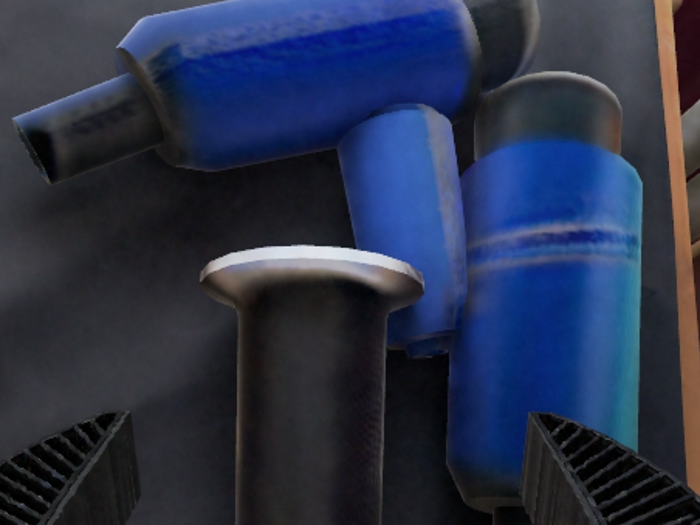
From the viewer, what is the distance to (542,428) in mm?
150

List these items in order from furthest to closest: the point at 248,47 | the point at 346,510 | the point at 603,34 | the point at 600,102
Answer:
the point at 603,34 > the point at 600,102 > the point at 248,47 > the point at 346,510

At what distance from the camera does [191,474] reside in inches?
9.00

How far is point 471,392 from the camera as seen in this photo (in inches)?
9.20

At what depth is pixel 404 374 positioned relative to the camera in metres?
0.272

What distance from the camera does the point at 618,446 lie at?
14.3 centimetres

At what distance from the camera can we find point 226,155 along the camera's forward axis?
0.262m

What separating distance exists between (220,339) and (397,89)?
133 mm

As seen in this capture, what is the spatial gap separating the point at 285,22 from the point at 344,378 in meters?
0.147

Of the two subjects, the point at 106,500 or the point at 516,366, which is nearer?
the point at 106,500

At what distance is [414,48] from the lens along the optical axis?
0.900 ft

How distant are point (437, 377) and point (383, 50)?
14.3cm

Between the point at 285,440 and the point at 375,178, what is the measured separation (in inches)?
4.75

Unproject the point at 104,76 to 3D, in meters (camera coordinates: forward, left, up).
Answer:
(0.297, 0.116, 0.088)

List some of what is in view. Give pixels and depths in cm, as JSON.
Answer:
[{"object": "large blue cylinder", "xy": [488, 25], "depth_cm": 30.0}, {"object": "black thread spool", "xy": [282, 440], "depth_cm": 19.2}]

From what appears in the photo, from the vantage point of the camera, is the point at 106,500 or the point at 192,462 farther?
the point at 192,462

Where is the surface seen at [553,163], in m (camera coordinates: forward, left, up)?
(0.254, -0.082, 0.040)

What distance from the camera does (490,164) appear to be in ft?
0.883
